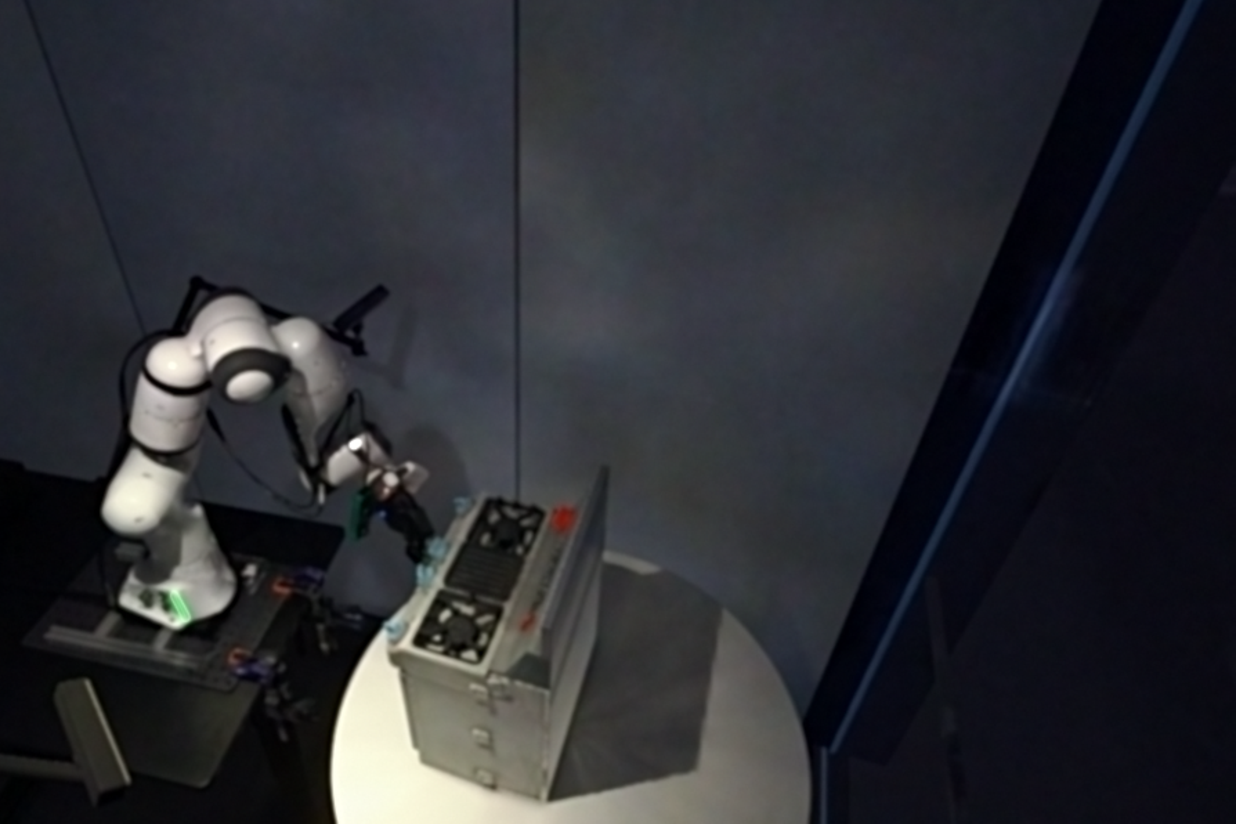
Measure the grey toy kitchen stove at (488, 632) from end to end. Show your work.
Actual size ≈ 51.4 cm
Edges: (446, 772), (529, 502)
Size in pixels = √((529 - 446)² + (772 - 502)²) = 282 px
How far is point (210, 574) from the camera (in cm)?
153.4
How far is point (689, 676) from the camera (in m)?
1.621
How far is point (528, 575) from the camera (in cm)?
137.0
